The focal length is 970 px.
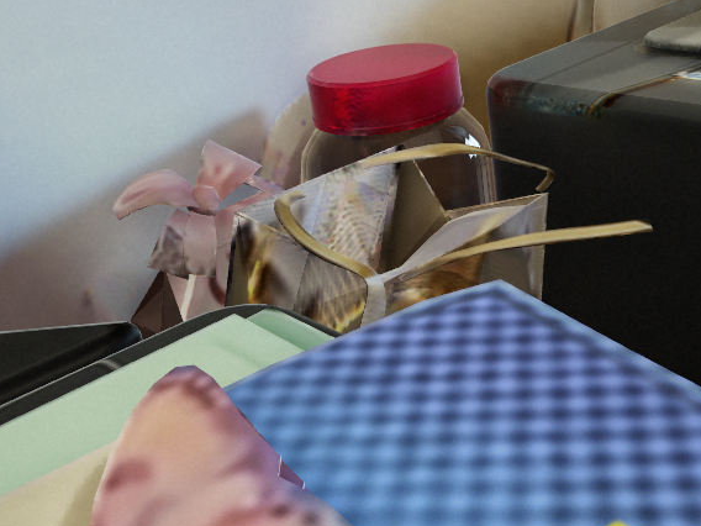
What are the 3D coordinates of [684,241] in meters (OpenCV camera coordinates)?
(0.106, -0.007, 0.302)

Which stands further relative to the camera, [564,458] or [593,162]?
[593,162]

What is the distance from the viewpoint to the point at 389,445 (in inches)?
4.73

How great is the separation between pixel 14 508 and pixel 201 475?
35 mm

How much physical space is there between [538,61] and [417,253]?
0.375 ft

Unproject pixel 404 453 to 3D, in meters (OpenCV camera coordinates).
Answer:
(0.007, 0.023, 0.118)

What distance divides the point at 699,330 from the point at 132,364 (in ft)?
0.655

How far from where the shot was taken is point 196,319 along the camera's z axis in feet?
0.711

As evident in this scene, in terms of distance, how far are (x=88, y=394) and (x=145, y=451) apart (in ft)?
0.255

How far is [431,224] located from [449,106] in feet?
0.394

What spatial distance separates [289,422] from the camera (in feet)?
0.420

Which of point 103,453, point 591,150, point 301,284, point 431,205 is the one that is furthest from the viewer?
point 591,150

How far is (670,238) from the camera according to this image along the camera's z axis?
0.305 meters

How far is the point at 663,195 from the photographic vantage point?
0.987 ft

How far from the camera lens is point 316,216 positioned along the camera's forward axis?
30.0cm

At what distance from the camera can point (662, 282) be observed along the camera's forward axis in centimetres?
31.5

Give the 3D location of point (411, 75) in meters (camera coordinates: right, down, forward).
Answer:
(0.024, -0.074, 0.384)

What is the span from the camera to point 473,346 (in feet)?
0.452

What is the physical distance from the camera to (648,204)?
1.006 ft

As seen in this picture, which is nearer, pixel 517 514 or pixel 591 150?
pixel 517 514

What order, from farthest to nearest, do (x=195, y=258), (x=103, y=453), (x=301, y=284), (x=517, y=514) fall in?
(x=195, y=258)
(x=301, y=284)
(x=103, y=453)
(x=517, y=514)

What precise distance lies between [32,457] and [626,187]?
0.700 ft

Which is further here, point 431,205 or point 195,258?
point 195,258
